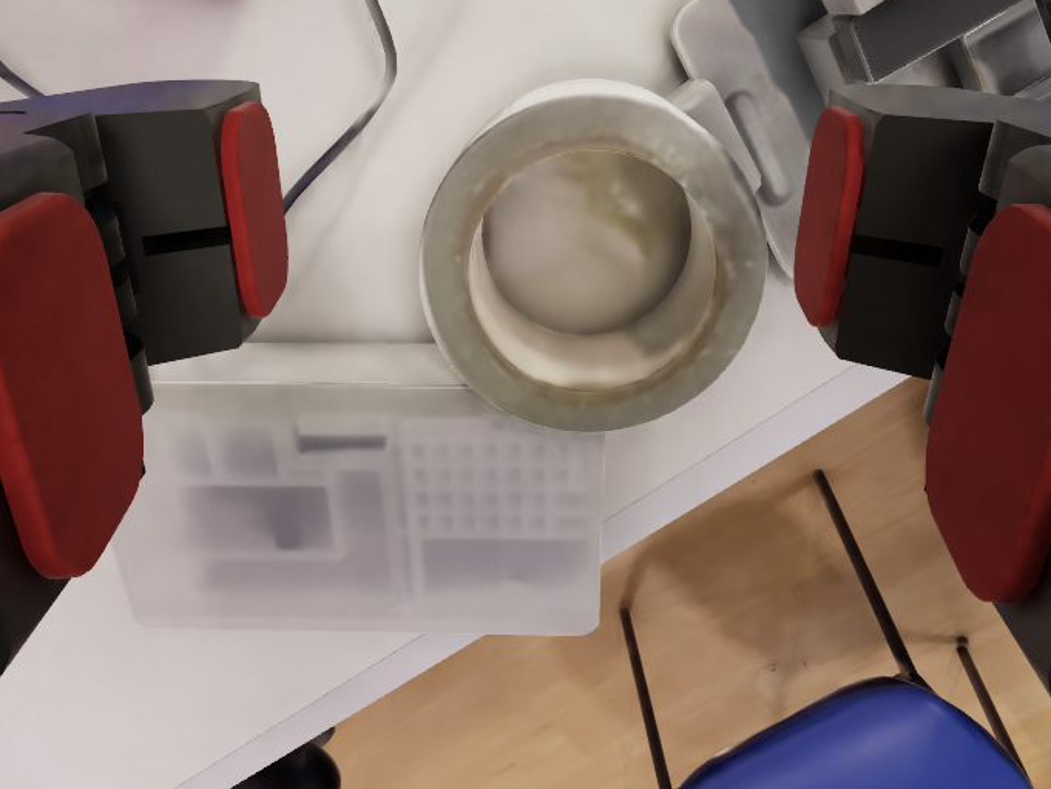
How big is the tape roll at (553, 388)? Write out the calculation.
True size ~ 10.4 cm
Edges: (493, 405), (692, 119)
Size in pixels = sqrt((692 - 493)**2 + (405 - 119)**2) = 348 px
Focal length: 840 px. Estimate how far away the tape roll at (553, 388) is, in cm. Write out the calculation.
Distance = focal length * true size / size in pixels = 840 * 10.4 / 348 = 25.1 cm
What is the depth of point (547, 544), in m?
0.307
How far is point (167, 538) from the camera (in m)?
0.313
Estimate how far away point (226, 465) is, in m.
0.299
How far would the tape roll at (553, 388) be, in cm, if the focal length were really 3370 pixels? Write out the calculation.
Distance = focal length * true size / size in pixels = 3370 * 10.4 / 348 = 100.7 cm
